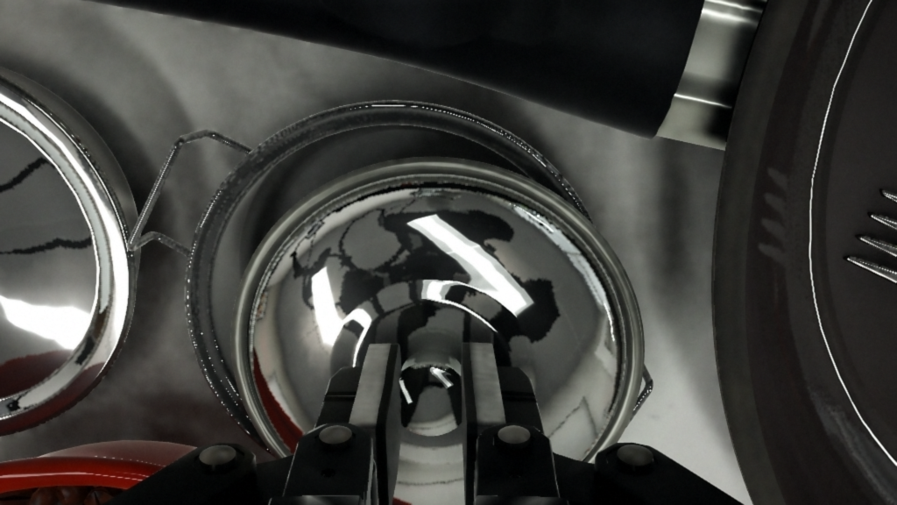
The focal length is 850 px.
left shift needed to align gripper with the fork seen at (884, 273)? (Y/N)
N

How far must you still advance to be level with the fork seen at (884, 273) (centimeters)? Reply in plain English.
Around 4.1cm to go.

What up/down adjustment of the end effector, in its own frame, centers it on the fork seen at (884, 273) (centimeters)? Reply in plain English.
Shift 1.1cm up to line up.

